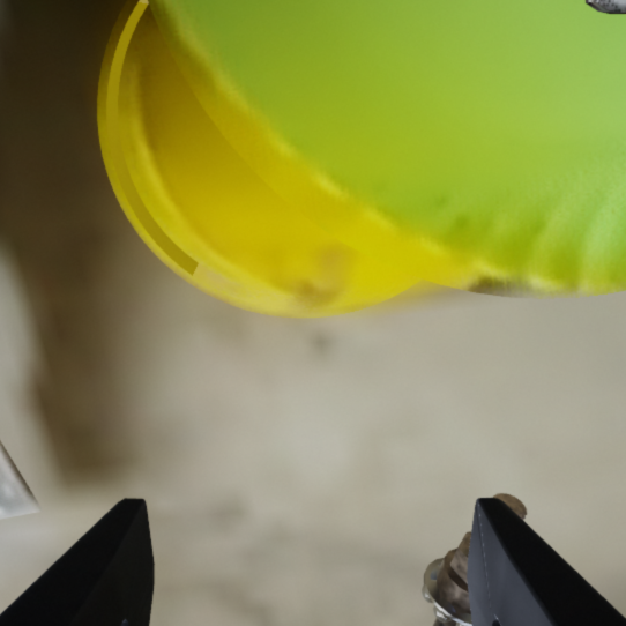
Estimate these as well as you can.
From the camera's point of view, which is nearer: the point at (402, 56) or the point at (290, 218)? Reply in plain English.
The point at (402, 56), I think.
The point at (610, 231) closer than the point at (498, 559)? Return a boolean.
false
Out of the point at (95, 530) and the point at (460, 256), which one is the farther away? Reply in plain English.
The point at (460, 256) is farther.
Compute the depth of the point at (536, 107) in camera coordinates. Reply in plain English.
I'd say 178 millimetres.
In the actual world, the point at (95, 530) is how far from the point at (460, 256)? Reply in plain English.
That's roughly 102 millimetres.
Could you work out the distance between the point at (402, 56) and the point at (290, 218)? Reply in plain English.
Estimated: 47 millimetres.
